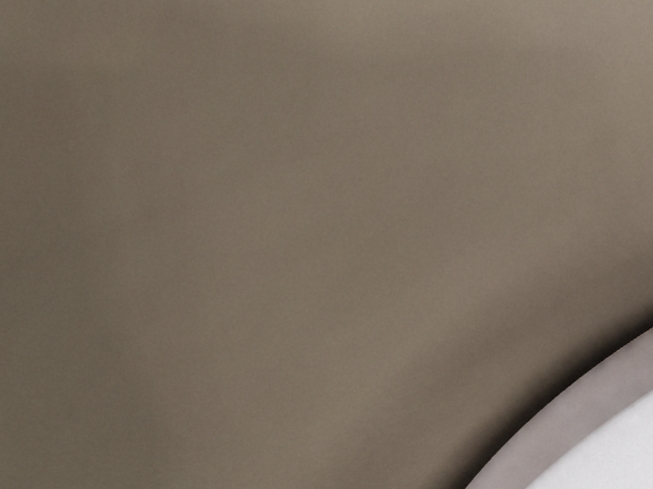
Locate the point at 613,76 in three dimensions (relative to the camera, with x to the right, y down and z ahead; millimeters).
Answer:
(39, -23, 212)

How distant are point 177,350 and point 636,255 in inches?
2.79

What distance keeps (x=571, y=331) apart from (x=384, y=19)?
0.072 metres

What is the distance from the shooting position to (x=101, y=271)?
211mm

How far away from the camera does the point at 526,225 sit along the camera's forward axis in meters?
0.227

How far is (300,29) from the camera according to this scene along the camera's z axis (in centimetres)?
19.3

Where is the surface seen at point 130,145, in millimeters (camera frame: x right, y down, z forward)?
(-24, -12, 198)

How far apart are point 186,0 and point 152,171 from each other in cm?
2.6

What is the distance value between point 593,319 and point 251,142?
71 mm

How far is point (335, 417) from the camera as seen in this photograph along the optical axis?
0.798 ft

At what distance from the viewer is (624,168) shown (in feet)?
0.737

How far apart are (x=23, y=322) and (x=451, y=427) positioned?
0.246 ft

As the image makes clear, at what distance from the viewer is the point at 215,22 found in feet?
0.621

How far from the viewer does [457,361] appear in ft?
0.796

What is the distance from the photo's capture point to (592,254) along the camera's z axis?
0.235 m

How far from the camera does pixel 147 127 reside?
19.7 centimetres

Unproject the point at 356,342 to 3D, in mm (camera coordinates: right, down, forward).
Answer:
(4, 14, 233)
